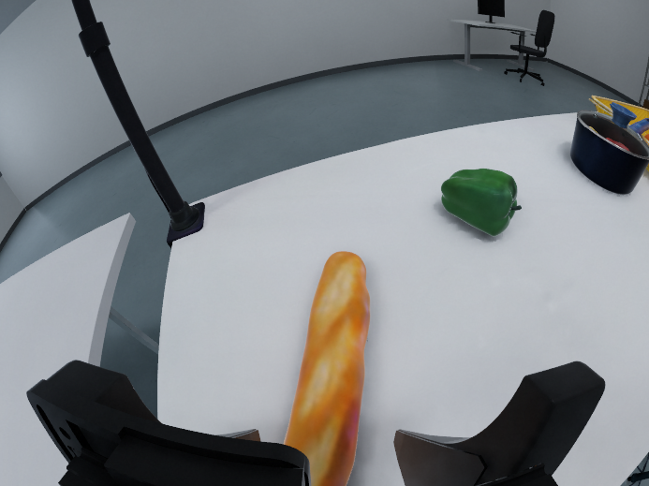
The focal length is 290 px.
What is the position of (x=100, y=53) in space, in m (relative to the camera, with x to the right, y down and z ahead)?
(-0.270, -0.230, 0.215)

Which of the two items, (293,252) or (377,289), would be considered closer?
(377,289)

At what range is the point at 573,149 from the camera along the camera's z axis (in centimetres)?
37.0

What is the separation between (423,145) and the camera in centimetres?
47.4

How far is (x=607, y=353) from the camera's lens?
17.6cm

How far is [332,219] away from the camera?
37.8 cm

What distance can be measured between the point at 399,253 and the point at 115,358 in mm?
1494

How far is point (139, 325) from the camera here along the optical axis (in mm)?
1219

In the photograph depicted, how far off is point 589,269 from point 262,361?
397 millimetres

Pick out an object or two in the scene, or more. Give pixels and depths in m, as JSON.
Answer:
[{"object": "green bell pepper", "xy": [491, 193], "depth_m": 0.269}, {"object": "orange brown baguette", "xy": [317, 404], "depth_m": 0.188}, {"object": "dark blue pot", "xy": [597, 168], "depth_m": 0.316}]

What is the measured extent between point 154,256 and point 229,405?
1.650 metres

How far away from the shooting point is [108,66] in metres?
0.231

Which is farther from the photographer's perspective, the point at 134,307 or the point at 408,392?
the point at 134,307

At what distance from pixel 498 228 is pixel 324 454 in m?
0.286

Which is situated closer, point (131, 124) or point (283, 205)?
point (131, 124)

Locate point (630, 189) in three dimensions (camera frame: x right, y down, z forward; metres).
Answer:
(0.545, -0.097, 0.291)

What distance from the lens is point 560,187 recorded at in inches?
13.65

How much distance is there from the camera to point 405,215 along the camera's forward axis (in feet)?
1.180
